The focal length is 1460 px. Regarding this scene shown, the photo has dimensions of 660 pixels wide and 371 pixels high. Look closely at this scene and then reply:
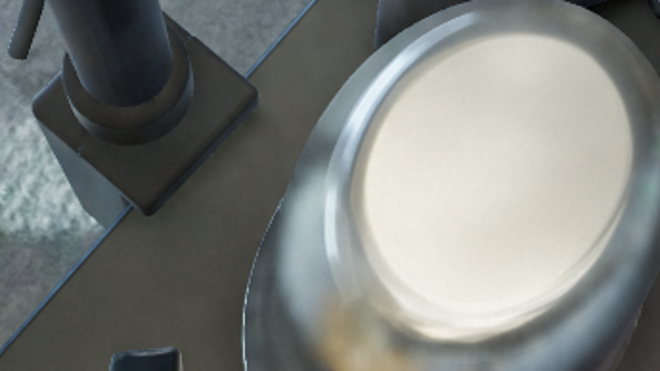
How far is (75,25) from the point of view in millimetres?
242

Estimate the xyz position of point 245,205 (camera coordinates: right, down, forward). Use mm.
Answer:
(-17, 4, 293)

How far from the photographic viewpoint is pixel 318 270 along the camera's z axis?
0.23 m

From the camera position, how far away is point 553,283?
0.741 ft

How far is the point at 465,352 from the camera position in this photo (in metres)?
0.23

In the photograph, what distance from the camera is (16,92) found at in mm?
1123

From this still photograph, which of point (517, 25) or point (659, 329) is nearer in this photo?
point (517, 25)

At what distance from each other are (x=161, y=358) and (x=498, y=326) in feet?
0.29

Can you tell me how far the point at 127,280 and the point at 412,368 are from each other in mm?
81

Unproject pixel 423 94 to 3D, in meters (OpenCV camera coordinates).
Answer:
(0.015, -0.015, 0.235)

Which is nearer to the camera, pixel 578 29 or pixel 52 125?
pixel 578 29

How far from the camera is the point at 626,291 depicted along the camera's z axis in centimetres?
23.3

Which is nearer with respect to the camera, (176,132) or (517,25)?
(517,25)

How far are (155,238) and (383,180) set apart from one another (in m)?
0.07

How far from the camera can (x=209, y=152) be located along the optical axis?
29.2 centimetres

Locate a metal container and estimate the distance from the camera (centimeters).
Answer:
(418, 211), 22.9 centimeters

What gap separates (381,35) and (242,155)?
0.125 feet

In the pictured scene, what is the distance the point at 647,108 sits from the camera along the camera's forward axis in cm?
23.6
